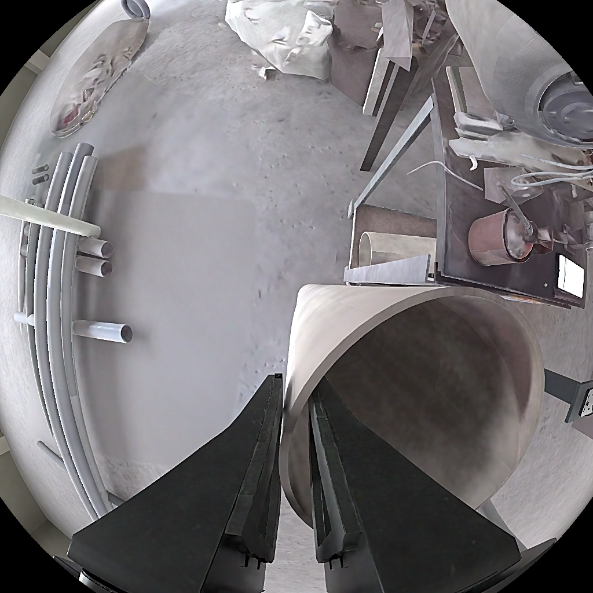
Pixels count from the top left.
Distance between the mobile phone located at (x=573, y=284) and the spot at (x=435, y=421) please 558mm
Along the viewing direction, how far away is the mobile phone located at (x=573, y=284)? 293mm
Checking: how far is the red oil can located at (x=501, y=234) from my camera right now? 223mm
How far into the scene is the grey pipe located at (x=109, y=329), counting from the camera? 1207mm
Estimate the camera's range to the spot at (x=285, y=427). 61mm
